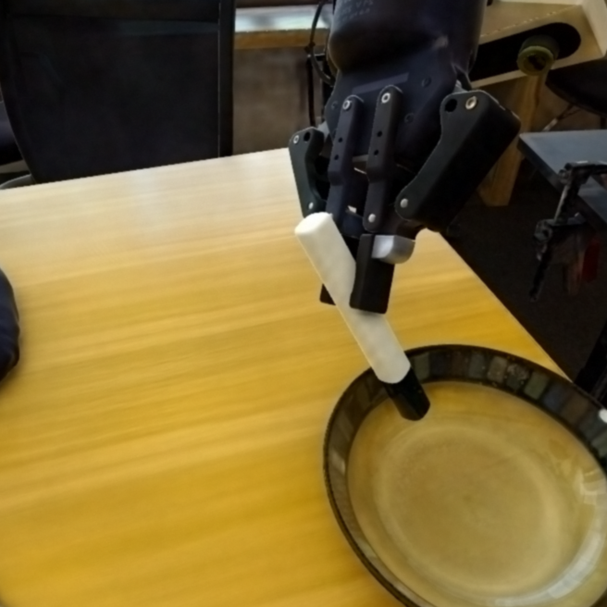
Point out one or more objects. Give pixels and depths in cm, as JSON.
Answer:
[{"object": "white marker", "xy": [384, 343], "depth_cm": 26.4}]

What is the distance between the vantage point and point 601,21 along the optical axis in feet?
0.86

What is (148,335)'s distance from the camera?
0.48 metres

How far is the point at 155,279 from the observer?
547 mm

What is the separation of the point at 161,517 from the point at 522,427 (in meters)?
0.27

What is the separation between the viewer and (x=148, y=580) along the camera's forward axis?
318 mm

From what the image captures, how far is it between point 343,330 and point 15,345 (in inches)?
12.19

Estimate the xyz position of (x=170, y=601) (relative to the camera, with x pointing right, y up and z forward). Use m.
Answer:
(-0.084, -0.188, 0.309)

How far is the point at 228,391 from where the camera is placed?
0.43 m

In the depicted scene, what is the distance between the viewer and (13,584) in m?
0.32

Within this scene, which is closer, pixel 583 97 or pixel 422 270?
pixel 422 270

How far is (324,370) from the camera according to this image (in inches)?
17.64

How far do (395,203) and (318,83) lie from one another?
1983mm

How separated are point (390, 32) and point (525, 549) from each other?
312 mm

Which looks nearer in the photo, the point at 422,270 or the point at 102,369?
the point at 102,369

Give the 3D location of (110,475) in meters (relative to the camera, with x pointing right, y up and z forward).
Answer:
(-0.148, -0.131, 0.372)

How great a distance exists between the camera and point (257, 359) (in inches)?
18.05

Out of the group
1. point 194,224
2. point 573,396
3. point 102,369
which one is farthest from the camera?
point 194,224
